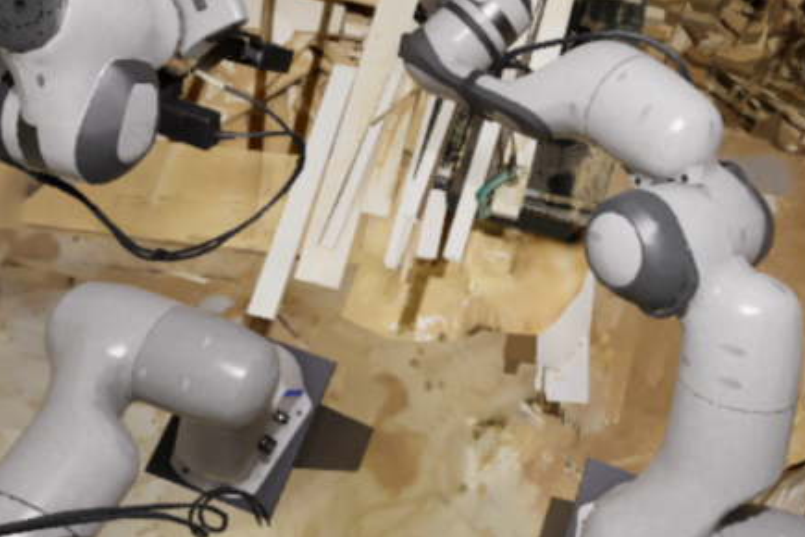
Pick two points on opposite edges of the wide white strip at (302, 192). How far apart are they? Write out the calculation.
Real size ≈ 55.3 cm
Opposite edges: (261, 316), (344, 66)
Size in the image = √((344 − 261)² + (316 − 66)²) = 263 px
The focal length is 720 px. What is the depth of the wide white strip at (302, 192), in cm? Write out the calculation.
Depth = focal length × real size / size in the image = 720 × 55.3 / 263 = 151.4 cm
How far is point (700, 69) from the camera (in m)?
2.190
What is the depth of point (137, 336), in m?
0.733
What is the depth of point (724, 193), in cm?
68.9
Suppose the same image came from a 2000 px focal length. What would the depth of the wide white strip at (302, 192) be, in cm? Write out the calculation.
Depth = focal length × real size / size in the image = 2000 × 55.3 / 263 = 420.5 cm
